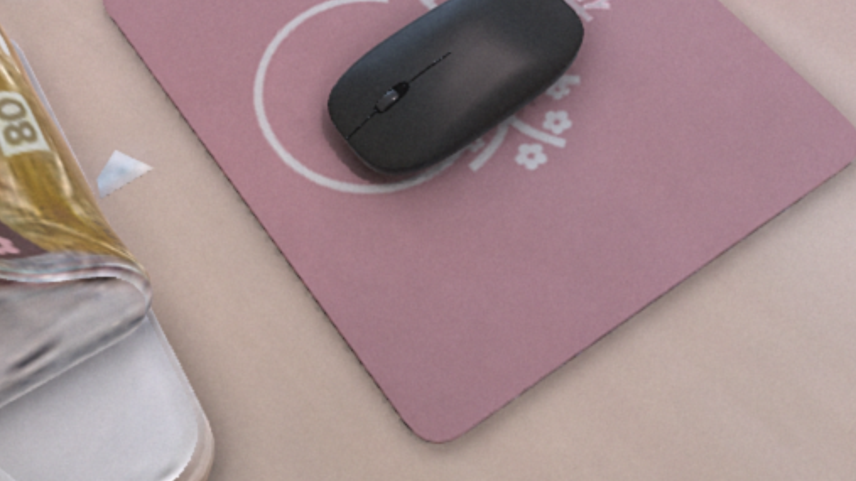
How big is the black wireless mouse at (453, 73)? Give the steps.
Real span ≈ 10.9 cm
Edge pixels: (348, 144), (563, 0)
Apparent span = √((563 − 348)² + (144 − 0)²) = 259 px
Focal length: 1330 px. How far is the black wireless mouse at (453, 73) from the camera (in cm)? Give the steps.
Distance from the camera = focal length × real span / apparent span = 1330 × 10.9 / 259 = 56.0 cm
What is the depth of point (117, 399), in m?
0.483
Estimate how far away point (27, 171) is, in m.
0.490
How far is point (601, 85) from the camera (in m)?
0.543
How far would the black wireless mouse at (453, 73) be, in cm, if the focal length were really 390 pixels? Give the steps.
Distance from the camera = focal length × real span / apparent span = 390 × 10.9 / 259 = 16.4 cm
